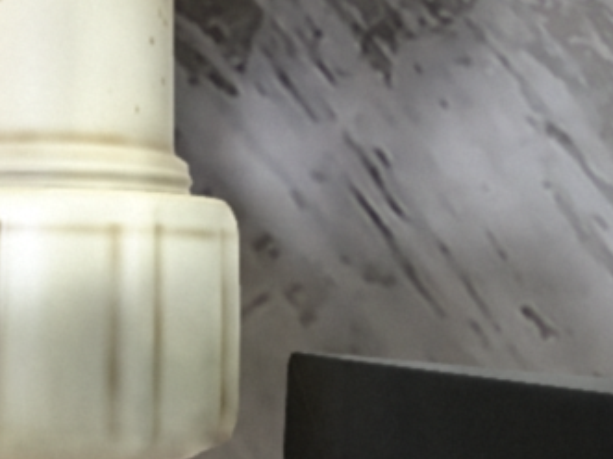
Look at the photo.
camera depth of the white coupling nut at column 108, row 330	63 mm
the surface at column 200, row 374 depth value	70 mm
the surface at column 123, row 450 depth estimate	63 mm
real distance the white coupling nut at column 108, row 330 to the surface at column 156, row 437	11 mm
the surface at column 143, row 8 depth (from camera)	73 mm
